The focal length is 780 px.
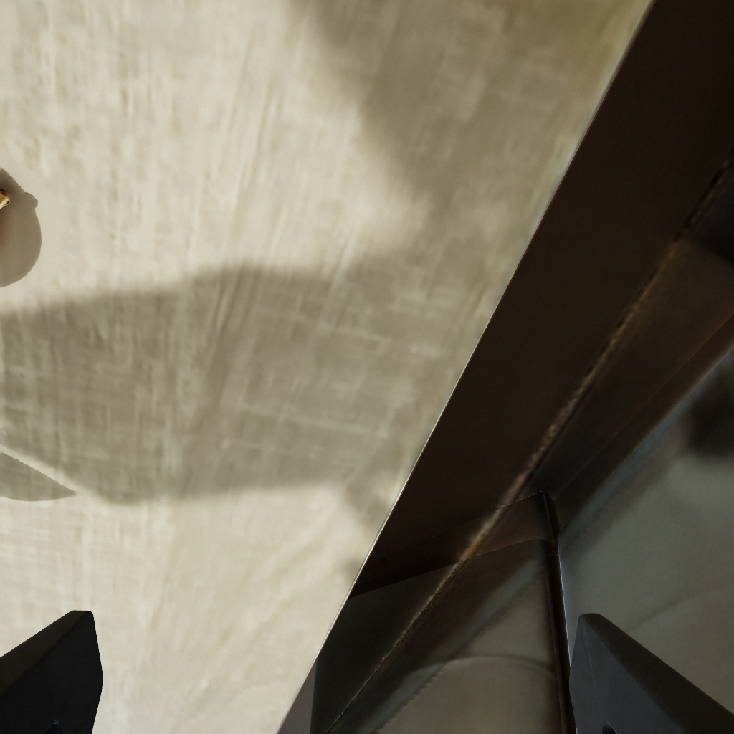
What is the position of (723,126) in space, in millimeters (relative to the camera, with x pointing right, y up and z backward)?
(293, 198, -641)

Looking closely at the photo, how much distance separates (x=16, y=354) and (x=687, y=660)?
1.841 feet

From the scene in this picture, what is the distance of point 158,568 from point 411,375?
0.148m

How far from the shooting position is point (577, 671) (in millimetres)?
112

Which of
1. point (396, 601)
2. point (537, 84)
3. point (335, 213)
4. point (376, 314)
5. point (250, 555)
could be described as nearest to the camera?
point (537, 84)

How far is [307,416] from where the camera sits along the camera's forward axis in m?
0.259

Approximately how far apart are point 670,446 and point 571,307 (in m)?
0.164

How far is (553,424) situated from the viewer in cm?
88.0

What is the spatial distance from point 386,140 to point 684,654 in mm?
560

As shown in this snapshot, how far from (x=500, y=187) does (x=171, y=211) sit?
87mm

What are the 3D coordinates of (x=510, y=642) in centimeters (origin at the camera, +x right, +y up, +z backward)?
(13.9, -26.7, -75.4)

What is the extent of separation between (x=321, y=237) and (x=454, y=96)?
0.170 feet

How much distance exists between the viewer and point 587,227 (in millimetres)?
707

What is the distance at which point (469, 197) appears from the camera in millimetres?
204

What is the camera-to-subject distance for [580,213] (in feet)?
2.288

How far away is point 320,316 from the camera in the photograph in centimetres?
23.1

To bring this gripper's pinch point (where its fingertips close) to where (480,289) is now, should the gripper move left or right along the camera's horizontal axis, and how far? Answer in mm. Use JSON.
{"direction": "right", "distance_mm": 37}

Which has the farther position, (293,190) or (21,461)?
(21,461)

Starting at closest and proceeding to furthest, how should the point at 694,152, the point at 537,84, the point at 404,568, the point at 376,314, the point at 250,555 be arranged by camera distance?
the point at 537,84 → the point at 376,314 → the point at 250,555 → the point at 694,152 → the point at 404,568

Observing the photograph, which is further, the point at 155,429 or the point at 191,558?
the point at 191,558

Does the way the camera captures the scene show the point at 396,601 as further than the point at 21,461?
Yes

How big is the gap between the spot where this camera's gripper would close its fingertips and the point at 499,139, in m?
0.130

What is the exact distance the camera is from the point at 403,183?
20.1 centimetres

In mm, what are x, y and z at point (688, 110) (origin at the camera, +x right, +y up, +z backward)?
(261, 208, -632)

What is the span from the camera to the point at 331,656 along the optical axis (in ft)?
2.946

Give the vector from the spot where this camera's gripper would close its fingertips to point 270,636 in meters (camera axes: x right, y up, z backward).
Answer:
(-0.040, -0.083, -0.242)

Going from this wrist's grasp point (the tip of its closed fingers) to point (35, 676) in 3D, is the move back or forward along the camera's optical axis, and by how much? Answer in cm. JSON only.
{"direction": "back", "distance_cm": 2.3}
